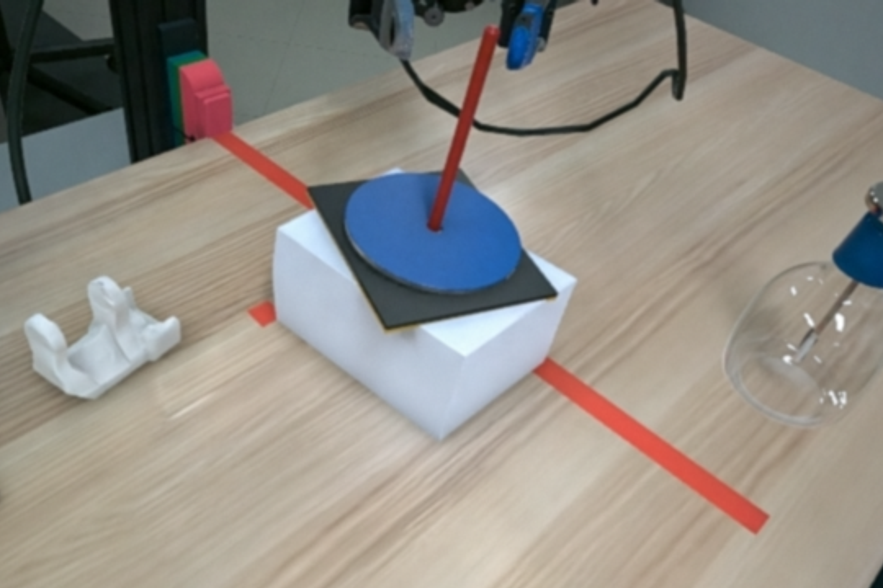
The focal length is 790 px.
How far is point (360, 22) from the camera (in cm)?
44.0
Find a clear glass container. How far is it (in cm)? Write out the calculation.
Position in the image: (805, 329)
Endpoints: (764, 416), (854, 281)
Span in the image = sqrt((854 - 764)**2 + (416 - 281)**2) = 162 px
Actual span ~ 10.3 cm
Distance = focal length * actual span / span in the image = 790 * 10.3 / 162 = 50.2 cm
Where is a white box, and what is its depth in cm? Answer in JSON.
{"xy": [432, 389], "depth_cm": 46.7}
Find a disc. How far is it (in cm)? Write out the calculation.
Position in the image: (393, 236)
Endpoints: (347, 207), (518, 260)
Span in the image = sqrt((518 - 347)**2 + (260 - 207)**2) = 179 px
Actual span ~ 11.0 cm
Distance = focal length * actual span / span in the image = 790 * 11.0 / 179 = 48.5 cm
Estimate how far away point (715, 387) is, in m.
0.556
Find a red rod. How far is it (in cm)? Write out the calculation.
Position in the image: (442, 203)
Endpoints: (433, 231), (494, 24)
Span in the image = sqrt((494 - 433)**2 + (231 - 24)**2) = 216 px
Actual span ~ 12.7 cm
Distance = focal length * actual span / span in the image = 790 * 12.7 / 216 = 46.4 cm
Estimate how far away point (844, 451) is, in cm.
53.0
